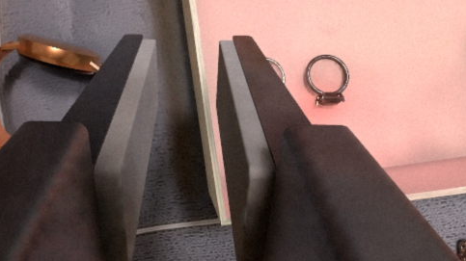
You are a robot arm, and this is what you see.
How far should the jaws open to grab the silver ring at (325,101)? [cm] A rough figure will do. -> 2
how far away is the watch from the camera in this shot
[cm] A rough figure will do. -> 15
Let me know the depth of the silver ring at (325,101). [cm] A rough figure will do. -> 16
